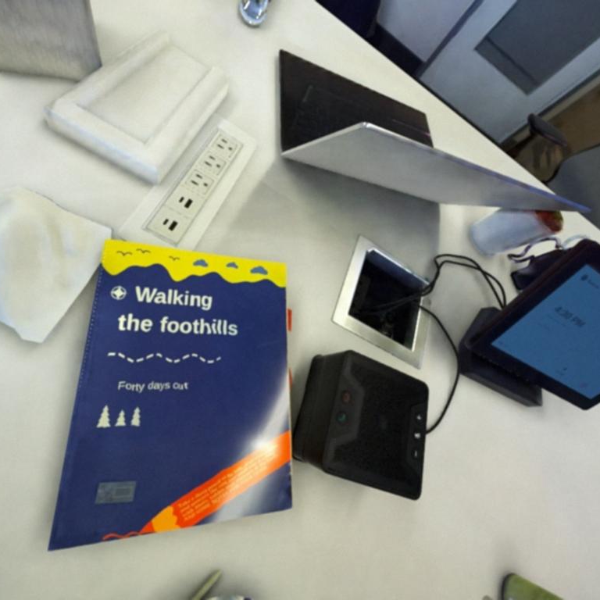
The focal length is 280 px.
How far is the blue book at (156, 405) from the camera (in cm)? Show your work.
Real span ≈ 18.5 cm
Edge pixels: (75, 394), (290, 424)
Span in pixels = √((290 − 75)² + (424 − 394)²) = 217 px
Distance from the camera = focal length × real span / span in pixels = 280 × 18.5 / 217 = 23.9 cm
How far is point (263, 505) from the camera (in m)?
0.241
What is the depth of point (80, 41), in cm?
30.6
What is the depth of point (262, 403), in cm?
26.6
